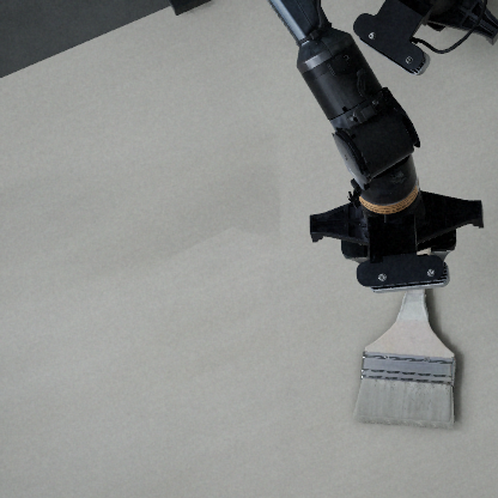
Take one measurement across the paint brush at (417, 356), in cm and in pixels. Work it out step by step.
True size ≈ 9.4 cm
Edges: (362, 352), (455, 360)
Size in the image = √((455 − 362)² + (360 − 352)²) = 93 px
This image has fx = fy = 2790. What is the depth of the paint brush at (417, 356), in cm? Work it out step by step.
Depth = focal length × true size ÷ size in the image = 2790 × 9.4 ÷ 93 = 282.0 cm
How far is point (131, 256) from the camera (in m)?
2.848
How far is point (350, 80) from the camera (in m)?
2.481
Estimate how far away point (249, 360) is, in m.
2.815
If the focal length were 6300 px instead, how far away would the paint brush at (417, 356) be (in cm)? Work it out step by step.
Depth = focal length × true size ÷ size in the image = 6300 × 9.4 ÷ 93 = 636.8 cm
